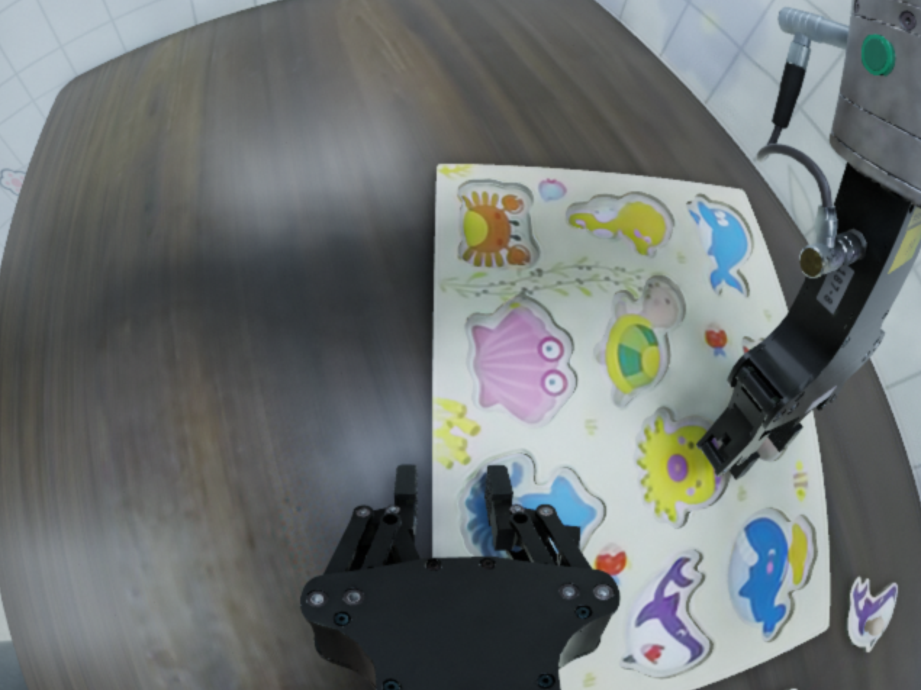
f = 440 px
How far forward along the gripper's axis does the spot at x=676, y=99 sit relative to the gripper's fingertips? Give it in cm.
Roughly 20.6 cm
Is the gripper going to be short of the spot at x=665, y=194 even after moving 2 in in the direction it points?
Yes
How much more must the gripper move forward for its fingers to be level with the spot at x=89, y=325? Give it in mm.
Roughly 61 mm
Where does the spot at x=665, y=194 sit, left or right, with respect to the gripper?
Right
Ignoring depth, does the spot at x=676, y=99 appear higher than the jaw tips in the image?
Yes
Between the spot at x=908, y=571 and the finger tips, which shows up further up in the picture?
The finger tips
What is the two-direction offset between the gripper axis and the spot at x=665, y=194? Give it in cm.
14.1 cm to the right, 11.0 cm up
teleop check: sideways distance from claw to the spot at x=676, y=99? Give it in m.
0.199 m to the right
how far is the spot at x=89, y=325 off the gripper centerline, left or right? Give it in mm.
216 mm to the left
